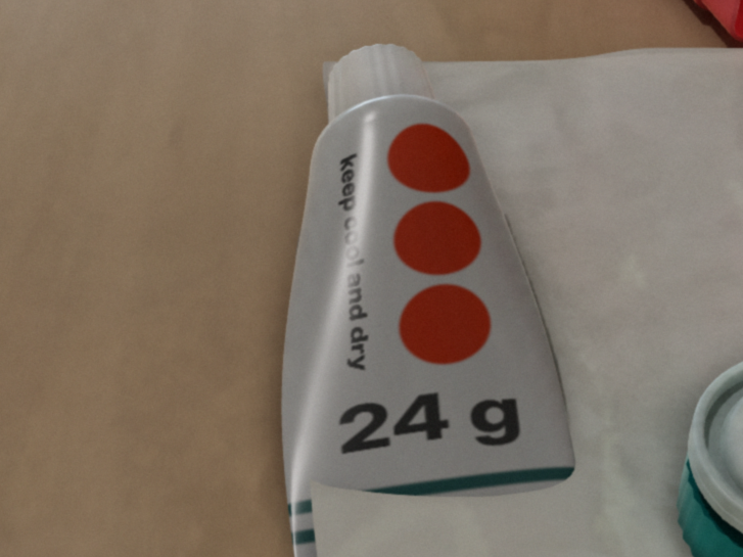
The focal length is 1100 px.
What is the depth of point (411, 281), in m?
0.147
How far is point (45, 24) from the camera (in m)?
0.230
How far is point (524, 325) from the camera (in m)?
0.146
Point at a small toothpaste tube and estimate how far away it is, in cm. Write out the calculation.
Position in the image: (385, 273)
Edge pixels: (283, 359), (544, 329)
Apparent size = √((544 - 283)² + (359 - 329)²) = 263 px
True size ≈ 3.5 cm
Depth = focal length × true size / apparent size = 1100 × 3.5 / 263 = 14.6 cm
